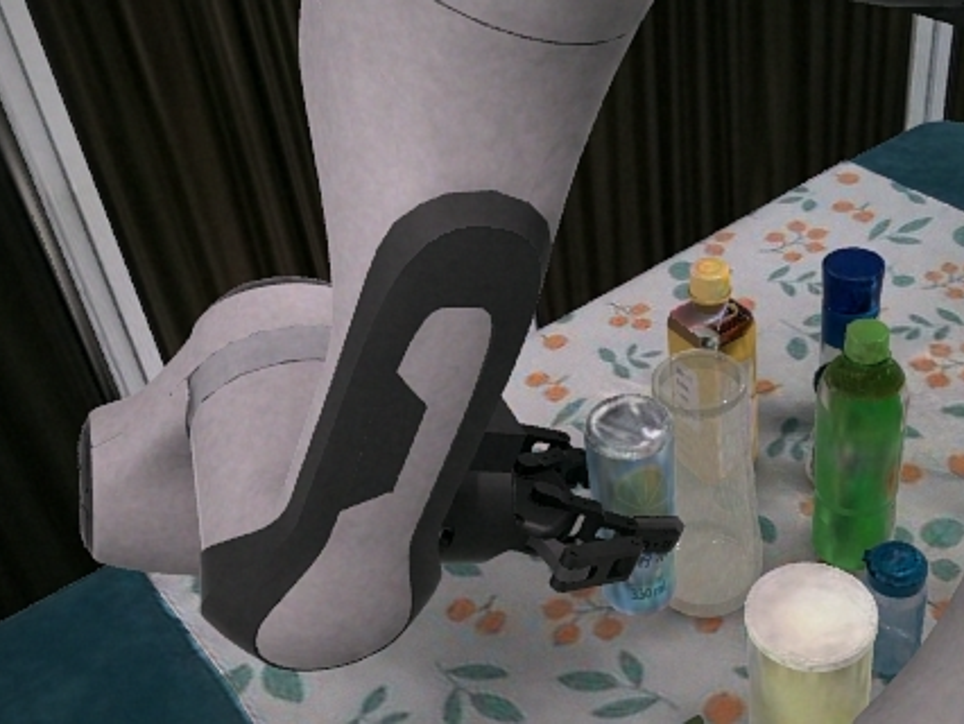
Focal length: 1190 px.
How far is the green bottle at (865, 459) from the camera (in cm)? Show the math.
Physical size ≈ 6.1 cm
Edges: (815, 457), (902, 462)
Size in the image = √((902 − 815)² + (462 − 457)²) = 87 px
Depth = focal length × physical size ÷ size in the image = 1190 × 6.1 ÷ 87 = 83.4 cm
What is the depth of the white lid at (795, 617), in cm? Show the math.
Physical size ≈ 7.9 cm
Edges: (745, 617), (877, 617)
Size in the image = 877 − 745 = 132 px
Depth = focal length × physical size ÷ size in the image = 1190 × 7.9 ÷ 132 = 71.2 cm
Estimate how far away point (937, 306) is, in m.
1.164
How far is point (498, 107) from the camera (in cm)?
36.4
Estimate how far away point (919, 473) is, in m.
0.984
